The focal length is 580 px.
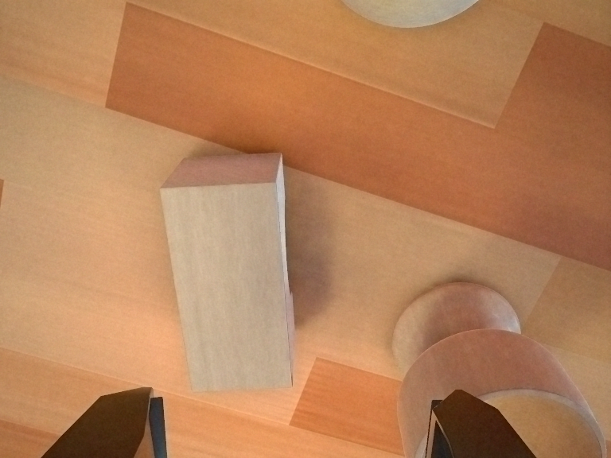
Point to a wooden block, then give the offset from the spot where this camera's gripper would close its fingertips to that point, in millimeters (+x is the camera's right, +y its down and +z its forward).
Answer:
[228, 229], offset (-17, -36, 35)

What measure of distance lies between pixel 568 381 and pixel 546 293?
0.050 metres

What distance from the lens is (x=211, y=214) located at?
14.4cm

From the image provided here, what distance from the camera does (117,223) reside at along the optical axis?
17.7 centimetres

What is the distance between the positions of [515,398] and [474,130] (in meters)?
0.075

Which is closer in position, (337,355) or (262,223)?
(262,223)

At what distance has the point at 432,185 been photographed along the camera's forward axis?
17.2 cm

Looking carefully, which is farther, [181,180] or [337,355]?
[337,355]

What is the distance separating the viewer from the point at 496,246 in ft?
0.589

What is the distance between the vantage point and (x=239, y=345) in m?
0.158

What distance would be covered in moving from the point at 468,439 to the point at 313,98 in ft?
0.334

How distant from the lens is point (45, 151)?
16.9cm

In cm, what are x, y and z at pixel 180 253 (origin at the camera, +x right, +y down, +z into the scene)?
(-3.2, 0.6, 14.8)

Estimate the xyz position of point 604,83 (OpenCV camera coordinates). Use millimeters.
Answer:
(83, -40, 161)

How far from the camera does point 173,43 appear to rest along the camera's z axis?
6.20 inches

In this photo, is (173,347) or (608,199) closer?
(608,199)

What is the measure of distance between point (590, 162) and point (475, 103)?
0.039 meters

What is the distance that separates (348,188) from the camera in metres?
0.173
